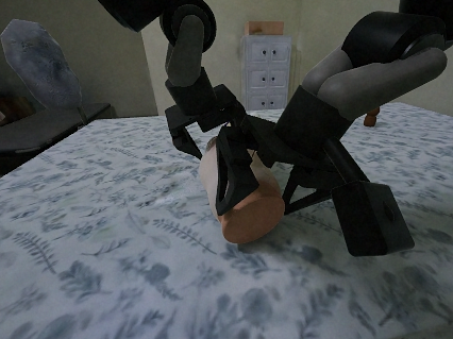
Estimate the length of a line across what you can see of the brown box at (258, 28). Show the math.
Physical size ≈ 28.8 cm
Endpoints: (244, 28), (282, 28)
Size in pixels = 282 - 244 = 38 px
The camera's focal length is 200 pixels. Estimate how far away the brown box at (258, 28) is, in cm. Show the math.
Distance = focal length × physical size / size in pixels = 200 × 28.8 / 38 = 151.6 cm
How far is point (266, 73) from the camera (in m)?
1.638
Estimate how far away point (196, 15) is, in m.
0.212
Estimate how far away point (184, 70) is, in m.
0.234
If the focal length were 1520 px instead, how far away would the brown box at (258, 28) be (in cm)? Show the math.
Distance = focal length × physical size / size in pixels = 1520 × 28.8 / 38 = 1152.0 cm
